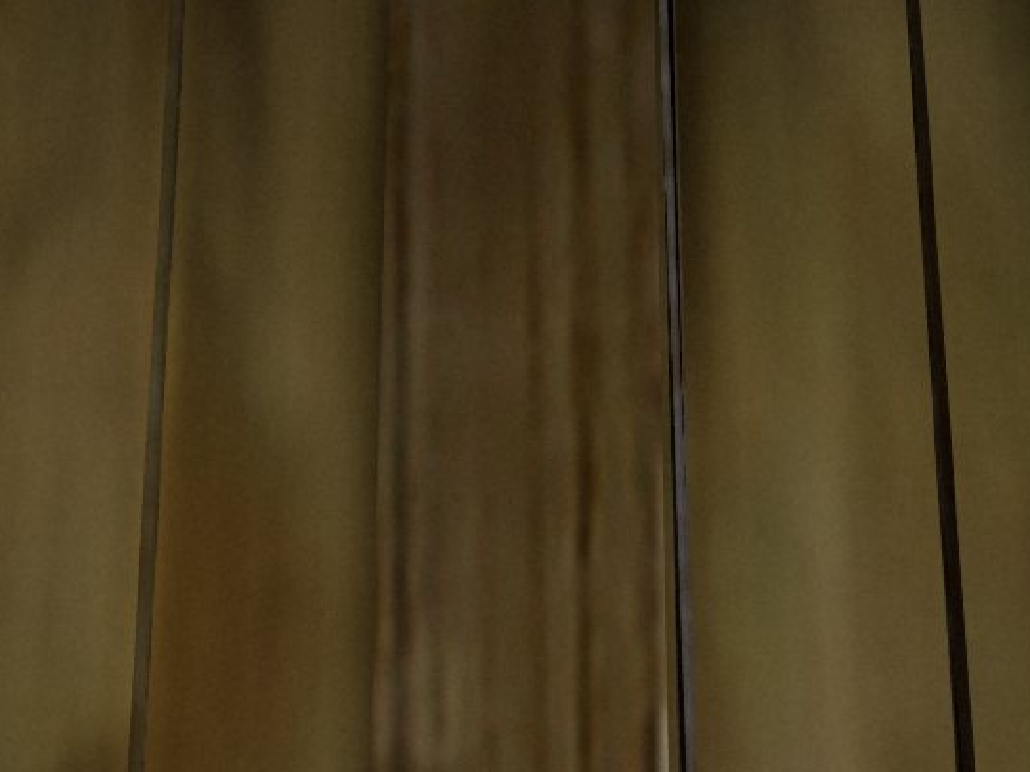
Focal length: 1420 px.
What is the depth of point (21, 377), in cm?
17.8
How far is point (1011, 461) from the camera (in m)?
0.174
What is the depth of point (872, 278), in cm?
17.9
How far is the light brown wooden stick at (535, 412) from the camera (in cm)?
15.7
